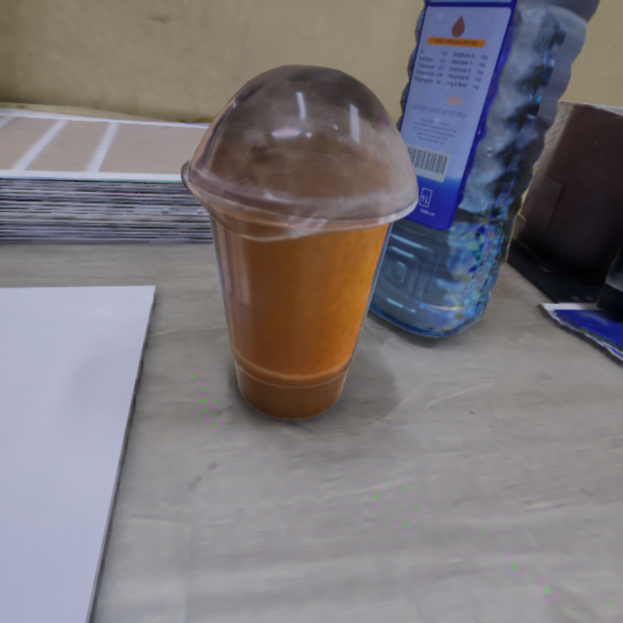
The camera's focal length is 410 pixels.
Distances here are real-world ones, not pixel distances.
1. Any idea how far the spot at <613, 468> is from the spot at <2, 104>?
62.2 centimeters
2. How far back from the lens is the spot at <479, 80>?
19.5 centimeters
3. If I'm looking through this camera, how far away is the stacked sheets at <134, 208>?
32.9 centimeters
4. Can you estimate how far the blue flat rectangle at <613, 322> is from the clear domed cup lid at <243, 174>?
30.2 centimeters
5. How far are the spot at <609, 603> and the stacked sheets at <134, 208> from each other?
36.0 centimeters
